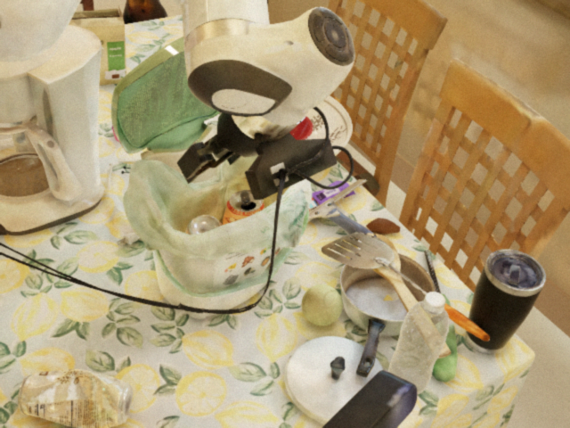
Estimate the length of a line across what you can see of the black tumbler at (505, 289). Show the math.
Actual span: about 17.9 cm
Endpoints: (476, 350), (524, 253)
Span in the image = sqrt((524 - 476)^2 + (350 - 253)^2) = 108 px
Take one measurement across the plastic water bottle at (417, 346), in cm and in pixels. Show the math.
Actual span: about 6.3 cm
Endpoints: (398, 339), (439, 354)
Span in the image = sqrt((439 - 398)^2 + (354 - 339)^2) = 44 px
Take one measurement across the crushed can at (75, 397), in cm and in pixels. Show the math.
Actual span: about 15.0 cm
Endpoints: (20, 386), (130, 408)
Span in the image = sqrt((130 - 20)^2 + (408 - 386)^2) = 112 px
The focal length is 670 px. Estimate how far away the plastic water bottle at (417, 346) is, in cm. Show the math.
Depth = focal length * actual span / span in the image = 670 * 6.3 / 44 = 95.9 cm
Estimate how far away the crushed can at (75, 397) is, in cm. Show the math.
Depth = focal length * actual span / span in the image = 670 * 15.0 / 112 = 89.7 cm
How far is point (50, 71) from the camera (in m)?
1.042
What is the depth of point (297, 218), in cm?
101.6
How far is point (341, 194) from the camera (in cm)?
132.9
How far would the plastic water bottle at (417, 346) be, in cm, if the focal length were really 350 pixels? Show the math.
Depth = focal length * actual span / span in the image = 350 * 6.3 / 44 = 50.1 cm
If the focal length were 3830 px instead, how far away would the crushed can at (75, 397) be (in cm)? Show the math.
Depth = focal length * actual span / span in the image = 3830 * 15.0 / 112 = 512.9 cm
